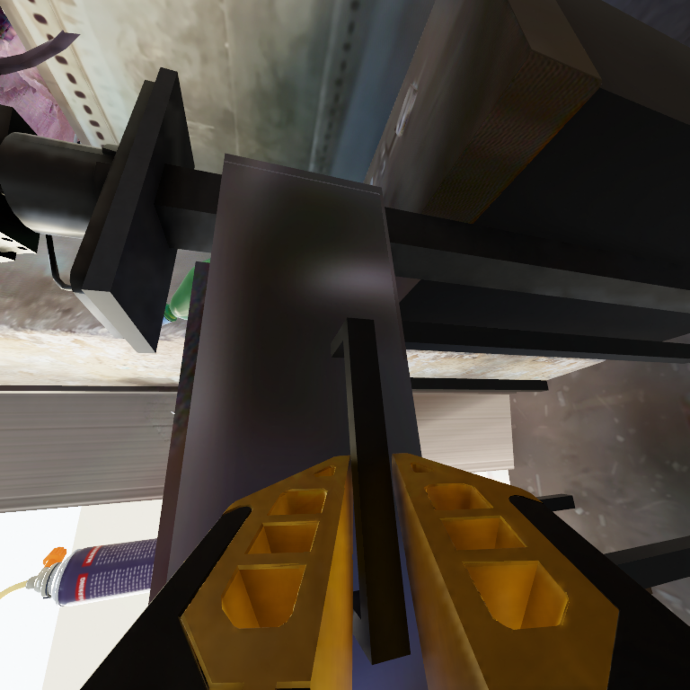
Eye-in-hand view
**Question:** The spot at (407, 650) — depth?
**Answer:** 7 centimeters.

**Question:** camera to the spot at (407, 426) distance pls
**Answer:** 12 centimeters.

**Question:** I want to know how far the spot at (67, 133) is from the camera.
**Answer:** 49 centimeters.

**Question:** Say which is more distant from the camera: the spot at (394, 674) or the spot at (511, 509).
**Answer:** The spot at (394, 674).

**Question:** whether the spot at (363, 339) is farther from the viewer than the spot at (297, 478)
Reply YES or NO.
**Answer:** YES.

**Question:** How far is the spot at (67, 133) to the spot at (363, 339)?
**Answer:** 70 centimeters.

